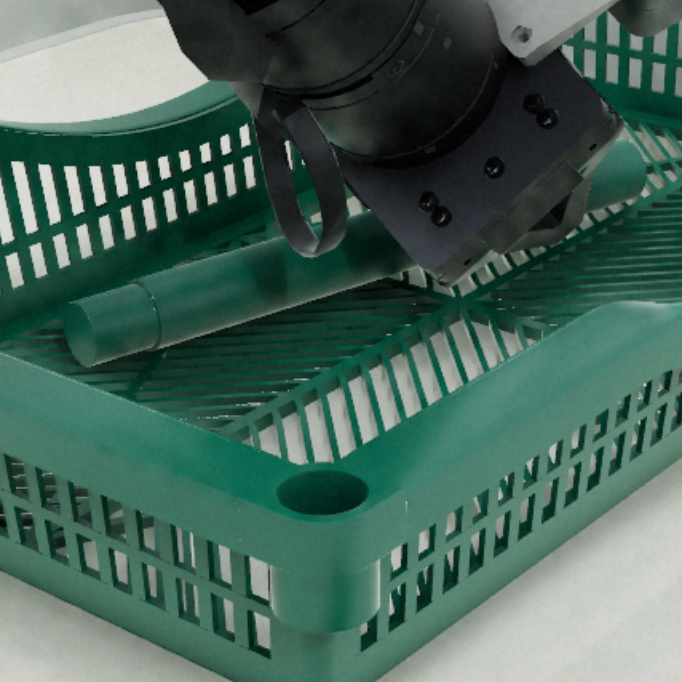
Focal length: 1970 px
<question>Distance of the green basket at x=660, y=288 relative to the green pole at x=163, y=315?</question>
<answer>I'd say 6.1 inches.</answer>
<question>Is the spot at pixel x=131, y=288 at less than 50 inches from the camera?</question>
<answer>yes</answer>
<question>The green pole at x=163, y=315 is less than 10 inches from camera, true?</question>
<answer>no</answer>
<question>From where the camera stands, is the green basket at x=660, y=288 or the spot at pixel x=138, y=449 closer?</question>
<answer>That would be the spot at pixel x=138, y=449.</answer>
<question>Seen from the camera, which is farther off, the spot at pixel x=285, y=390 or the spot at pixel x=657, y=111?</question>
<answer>That's the spot at pixel x=657, y=111.</answer>
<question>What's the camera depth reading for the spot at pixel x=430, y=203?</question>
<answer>About 20.7 inches from the camera.</answer>
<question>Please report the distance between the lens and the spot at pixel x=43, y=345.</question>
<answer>The depth is 22.1 inches.</answer>
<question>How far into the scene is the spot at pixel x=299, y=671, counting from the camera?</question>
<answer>15.6 inches from the camera.</answer>
